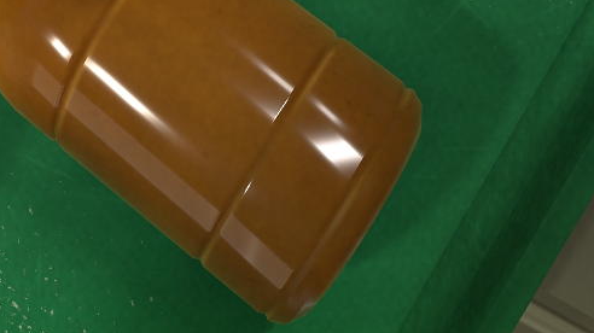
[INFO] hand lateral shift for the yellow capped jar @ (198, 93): left: 24 mm
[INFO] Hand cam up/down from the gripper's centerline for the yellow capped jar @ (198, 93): down
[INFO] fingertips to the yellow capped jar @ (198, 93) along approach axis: 87 mm
